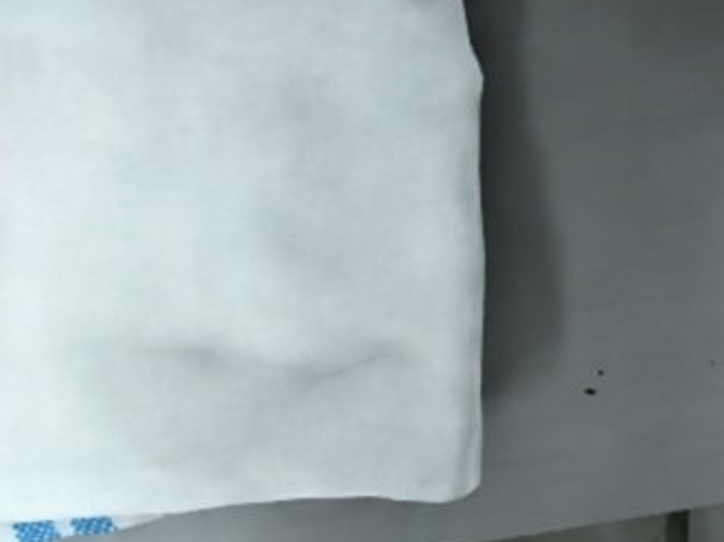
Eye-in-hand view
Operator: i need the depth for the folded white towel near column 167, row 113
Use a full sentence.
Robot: In this image, the depth of the folded white towel near column 167, row 113 is roughly 293mm.
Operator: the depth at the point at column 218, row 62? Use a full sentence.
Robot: Seen from the camera, the point at column 218, row 62 lies at a depth of 289mm.
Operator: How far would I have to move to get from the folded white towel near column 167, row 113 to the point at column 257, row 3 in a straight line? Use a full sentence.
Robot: From the folded white towel near column 167, row 113 to the point at column 257, row 3 it is 30mm.
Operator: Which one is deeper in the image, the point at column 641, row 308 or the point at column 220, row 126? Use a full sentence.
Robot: Between the point at column 220, row 126 and the point at column 641, row 308, the more distant from the lens is the point at column 641, row 308.
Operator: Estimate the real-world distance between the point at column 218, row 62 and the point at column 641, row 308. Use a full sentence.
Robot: The estimated distance from the point at column 641, row 308 to the point at column 218, row 62 is 135mm.
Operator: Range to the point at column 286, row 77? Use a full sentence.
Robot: Relative to the camera, the point at column 286, row 77 sits at a depth of 294mm.
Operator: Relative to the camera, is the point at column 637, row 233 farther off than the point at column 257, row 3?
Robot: Yes.
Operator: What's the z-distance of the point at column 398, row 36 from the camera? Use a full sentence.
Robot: The estimated depth of the point at column 398, row 36 from the camera is 296mm.
